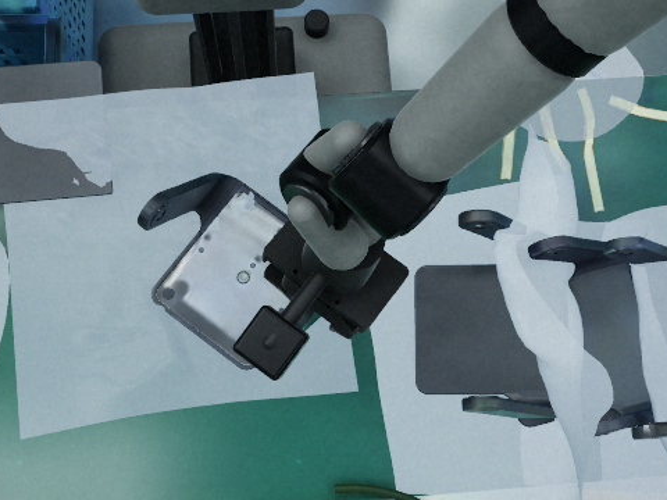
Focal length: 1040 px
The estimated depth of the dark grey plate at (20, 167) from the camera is 1.044m.
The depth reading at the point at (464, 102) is 0.602m.
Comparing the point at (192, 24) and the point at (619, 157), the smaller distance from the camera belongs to the point at (619, 157).
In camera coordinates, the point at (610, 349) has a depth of 1.004m.
